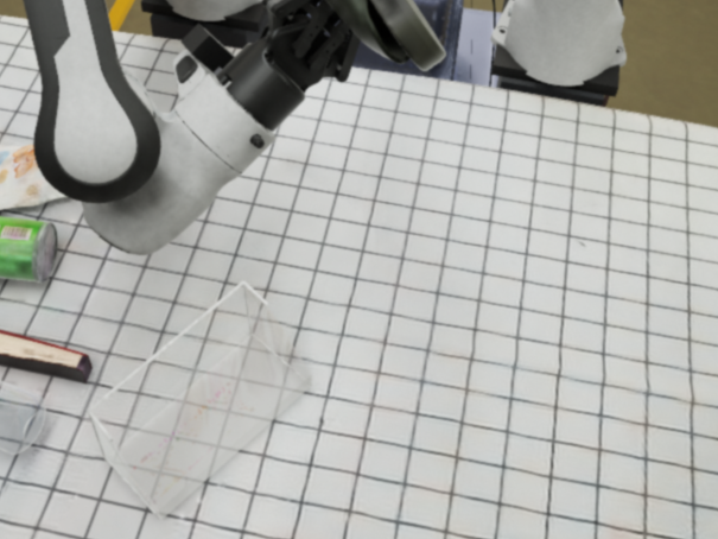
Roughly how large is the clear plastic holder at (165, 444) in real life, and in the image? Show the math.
Actual size ≈ 20.5 cm
Edges: (116, 471), (281, 325)
Size in pixels = √((281 − 116)² + (471 − 325)²) = 220 px
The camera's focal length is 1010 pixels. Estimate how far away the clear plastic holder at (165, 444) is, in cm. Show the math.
Distance = focal length × actual size / size in pixels = 1010 × 20.5 / 220 = 94.1 cm
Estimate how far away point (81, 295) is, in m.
1.118
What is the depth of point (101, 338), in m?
1.083
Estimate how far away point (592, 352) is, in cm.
110.5
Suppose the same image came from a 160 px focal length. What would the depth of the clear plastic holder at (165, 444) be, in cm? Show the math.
Distance = focal length × actual size / size in pixels = 160 × 20.5 / 220 = 14.9 cm
